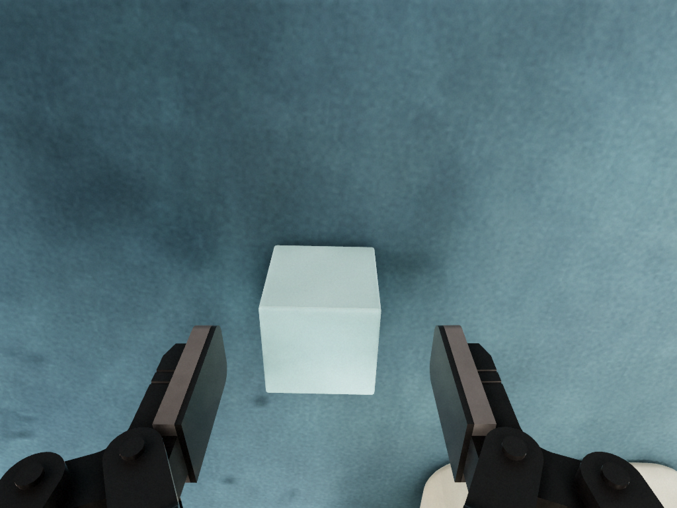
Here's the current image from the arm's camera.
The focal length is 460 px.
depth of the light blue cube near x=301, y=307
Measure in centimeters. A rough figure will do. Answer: 13
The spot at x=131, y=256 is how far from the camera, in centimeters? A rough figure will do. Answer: 17
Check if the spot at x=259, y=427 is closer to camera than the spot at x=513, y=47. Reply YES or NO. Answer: NO
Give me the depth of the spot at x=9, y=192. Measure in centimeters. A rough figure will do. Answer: 16
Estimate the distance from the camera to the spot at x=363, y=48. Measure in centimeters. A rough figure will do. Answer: 13
